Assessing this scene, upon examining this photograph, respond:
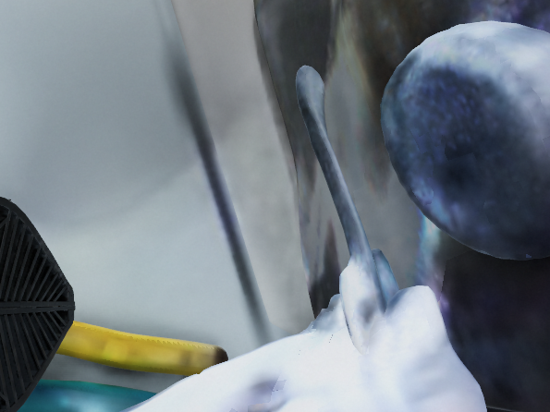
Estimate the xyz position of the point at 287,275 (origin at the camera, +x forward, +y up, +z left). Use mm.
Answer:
(260, -26, -5)

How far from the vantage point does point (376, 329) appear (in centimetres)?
17.9

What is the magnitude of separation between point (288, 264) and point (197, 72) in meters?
0.078

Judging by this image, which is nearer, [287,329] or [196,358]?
[196,358]

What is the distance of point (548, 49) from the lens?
134mm

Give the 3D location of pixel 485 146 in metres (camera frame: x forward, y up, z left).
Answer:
(0.142, 0.012, -0.042)

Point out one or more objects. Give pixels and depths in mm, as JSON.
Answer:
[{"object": "sewing machine dial", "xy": [545, 150], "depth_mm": 130}]

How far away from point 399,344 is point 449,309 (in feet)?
0.056

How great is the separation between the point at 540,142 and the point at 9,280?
0.375ft

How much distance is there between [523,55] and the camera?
134 mm

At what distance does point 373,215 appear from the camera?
208mm

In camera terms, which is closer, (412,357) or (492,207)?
(492,207)

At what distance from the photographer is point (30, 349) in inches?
6.48

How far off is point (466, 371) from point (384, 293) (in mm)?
28

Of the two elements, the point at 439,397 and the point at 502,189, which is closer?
the point at 502,189

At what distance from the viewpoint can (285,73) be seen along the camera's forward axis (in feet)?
0.807

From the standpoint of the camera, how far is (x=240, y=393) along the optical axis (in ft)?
0.628

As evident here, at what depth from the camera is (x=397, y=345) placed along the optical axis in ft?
0.579
